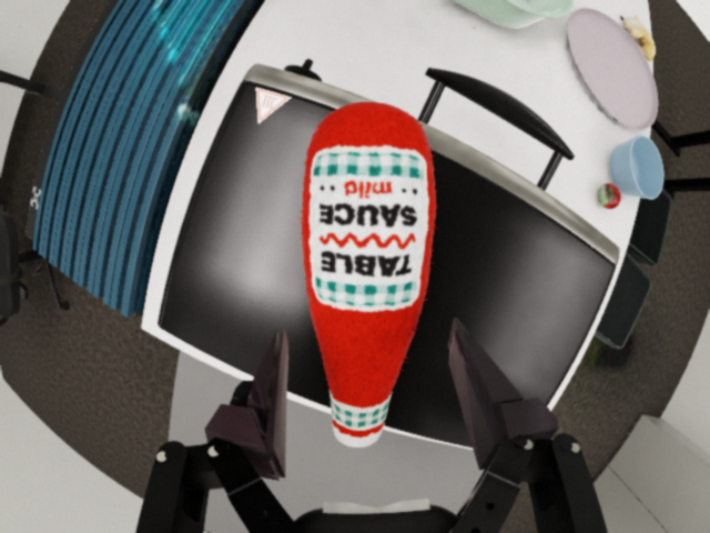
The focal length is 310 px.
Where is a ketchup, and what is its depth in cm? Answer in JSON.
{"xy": [387, 209], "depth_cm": 13.9}
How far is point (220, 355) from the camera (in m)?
0.227
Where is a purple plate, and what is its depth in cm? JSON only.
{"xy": [597, 61], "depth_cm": 34.9}
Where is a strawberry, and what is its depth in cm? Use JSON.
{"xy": [607, 191], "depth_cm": 36.0}
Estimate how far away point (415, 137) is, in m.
0.141
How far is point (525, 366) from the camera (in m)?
0.228
